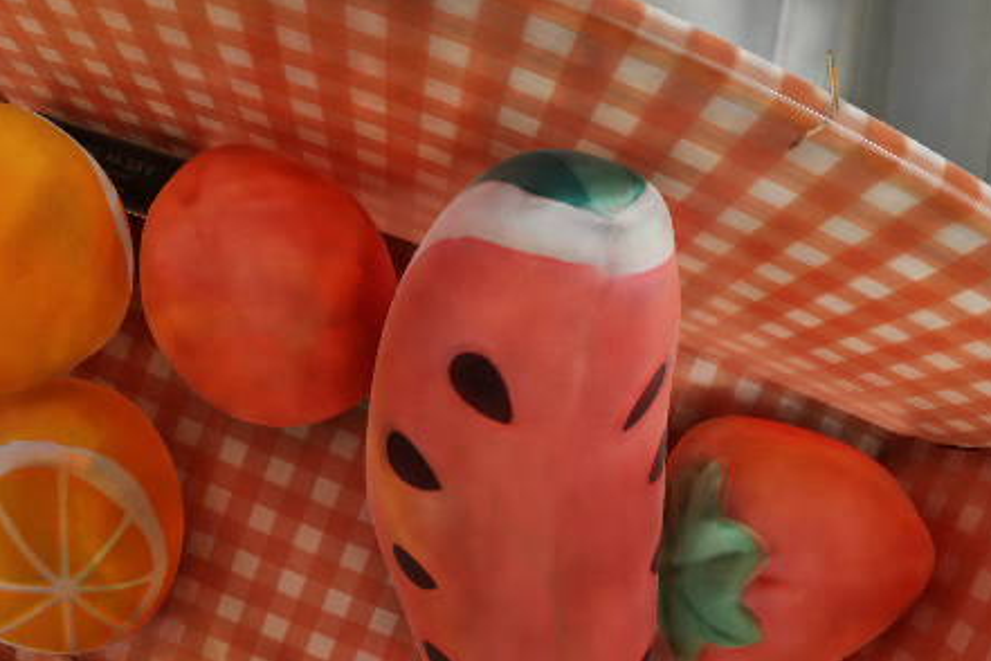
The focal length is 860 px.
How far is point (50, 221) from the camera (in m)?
0.123
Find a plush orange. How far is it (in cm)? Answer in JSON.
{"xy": [70, 506], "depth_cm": 13.0}
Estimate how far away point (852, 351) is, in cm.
13.4
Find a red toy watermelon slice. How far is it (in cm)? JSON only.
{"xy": [508, 489], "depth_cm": 12.0}
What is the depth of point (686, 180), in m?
0.103
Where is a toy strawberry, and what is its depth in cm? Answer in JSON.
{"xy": [776, 551], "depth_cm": 14.0}
